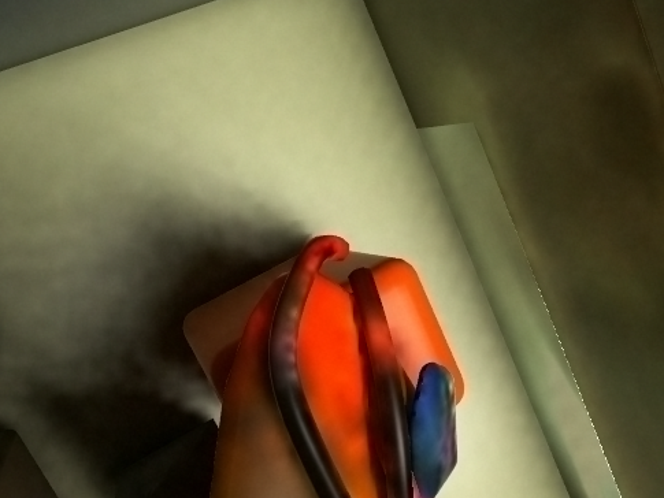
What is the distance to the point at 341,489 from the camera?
0.479 feet

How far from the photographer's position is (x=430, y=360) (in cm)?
20.7

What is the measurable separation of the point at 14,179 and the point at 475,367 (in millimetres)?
225

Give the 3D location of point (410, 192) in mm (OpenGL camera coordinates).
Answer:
(37, 27, -310)

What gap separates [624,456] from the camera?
278mm

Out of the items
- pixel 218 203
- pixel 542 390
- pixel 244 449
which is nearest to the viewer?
pixel 244 449

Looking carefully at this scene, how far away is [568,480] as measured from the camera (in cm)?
34.0

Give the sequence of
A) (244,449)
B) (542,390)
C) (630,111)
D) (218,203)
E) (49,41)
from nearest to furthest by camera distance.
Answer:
(244,449) → (630,111) → (49,41) → (218,203) → (542,390)

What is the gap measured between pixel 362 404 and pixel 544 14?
131 mm

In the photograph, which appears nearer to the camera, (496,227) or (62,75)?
(62,75)

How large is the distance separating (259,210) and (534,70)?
128mm

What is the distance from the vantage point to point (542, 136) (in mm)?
229

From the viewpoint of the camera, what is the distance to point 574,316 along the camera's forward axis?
26.3 centimetres

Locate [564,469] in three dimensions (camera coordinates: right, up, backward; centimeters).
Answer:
(12.3, -11.6, -33.8)

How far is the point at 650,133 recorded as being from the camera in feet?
0.608

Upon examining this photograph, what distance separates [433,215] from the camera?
0.314m

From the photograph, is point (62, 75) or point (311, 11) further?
point (311, 11)

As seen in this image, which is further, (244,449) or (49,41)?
(49,41)

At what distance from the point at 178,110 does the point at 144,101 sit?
0.046ft

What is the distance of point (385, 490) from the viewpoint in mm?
165

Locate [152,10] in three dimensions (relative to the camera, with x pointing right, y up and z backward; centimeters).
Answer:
(-6.9, 9.1, -25.4)

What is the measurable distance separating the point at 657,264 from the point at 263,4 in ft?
0.620

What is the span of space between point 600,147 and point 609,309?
0.067 m
